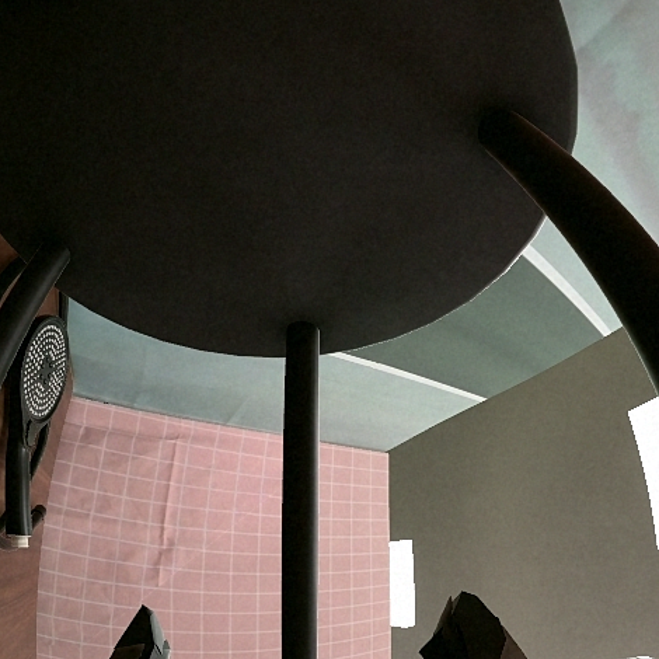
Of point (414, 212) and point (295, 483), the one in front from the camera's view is point (414, 212).
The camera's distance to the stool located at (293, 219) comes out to 16 centimeters.
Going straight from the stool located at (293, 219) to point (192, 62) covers 9 centimeters.
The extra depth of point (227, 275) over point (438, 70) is 9 centimeters.
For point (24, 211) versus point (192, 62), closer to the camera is point (192, 62).
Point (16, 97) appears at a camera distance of 9 centimeters.
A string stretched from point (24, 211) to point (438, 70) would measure 21 centimeters.
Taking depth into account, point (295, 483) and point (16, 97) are 24 centimeters apart.
